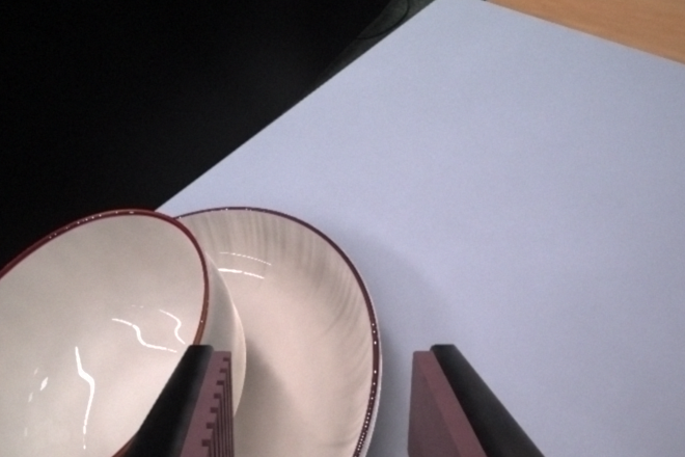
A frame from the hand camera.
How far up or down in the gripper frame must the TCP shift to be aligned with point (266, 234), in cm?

For the arm to point straight at point (266, 234), its up/down shift in the end effector's frame is 1.1 cm down.

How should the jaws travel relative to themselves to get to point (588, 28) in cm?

Go 15.3 cm right, 7.9 cm up and 27.1 cm forward.

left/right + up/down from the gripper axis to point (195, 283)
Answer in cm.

In the tool frame, pointing the fingers straight at point (195, 283) calls for a shift of 4.3 cm left and 2.2 cm down.

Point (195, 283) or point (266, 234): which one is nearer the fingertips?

Point (195, 283).

